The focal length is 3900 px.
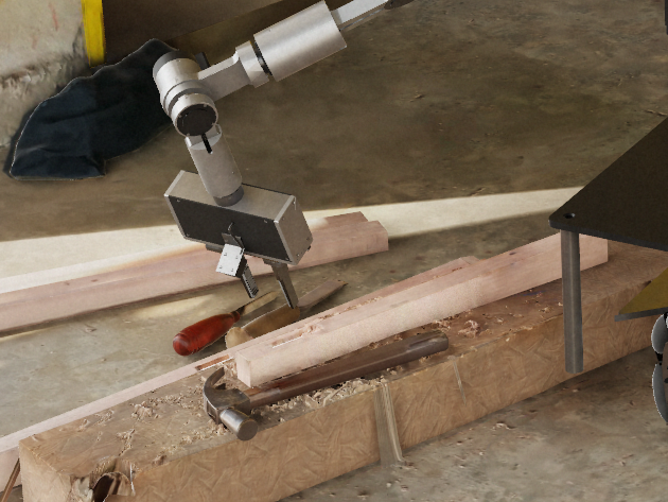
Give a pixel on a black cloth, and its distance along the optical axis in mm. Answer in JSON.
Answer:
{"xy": [71, 134], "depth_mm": 5108}

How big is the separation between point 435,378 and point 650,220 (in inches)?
15.18

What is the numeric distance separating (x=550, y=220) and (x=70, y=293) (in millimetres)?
806

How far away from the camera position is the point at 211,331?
181.82 inches

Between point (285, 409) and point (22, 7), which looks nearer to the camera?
point (285, 409)

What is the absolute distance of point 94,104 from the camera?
513.1cm

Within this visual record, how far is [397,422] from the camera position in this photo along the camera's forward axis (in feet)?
14.292

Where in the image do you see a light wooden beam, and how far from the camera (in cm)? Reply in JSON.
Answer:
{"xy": [308, 344], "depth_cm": 436.2}

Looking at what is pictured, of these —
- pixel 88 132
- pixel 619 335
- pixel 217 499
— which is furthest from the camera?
pixel 88 132

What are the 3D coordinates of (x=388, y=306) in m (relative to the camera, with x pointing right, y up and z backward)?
(0.062, -0.062, -4.419)

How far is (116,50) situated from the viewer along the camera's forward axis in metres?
5.300

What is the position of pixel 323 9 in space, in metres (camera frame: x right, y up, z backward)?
(-0.011, 0.273, -4.410)

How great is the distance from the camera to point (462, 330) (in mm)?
4424

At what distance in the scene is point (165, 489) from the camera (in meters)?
4.194

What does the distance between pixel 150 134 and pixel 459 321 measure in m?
0.838

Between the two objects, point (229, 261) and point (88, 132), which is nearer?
point (229, 261)

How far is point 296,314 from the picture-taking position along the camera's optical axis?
4.664 meters

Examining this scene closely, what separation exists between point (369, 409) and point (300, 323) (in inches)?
8.93

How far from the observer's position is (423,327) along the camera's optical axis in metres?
4.443
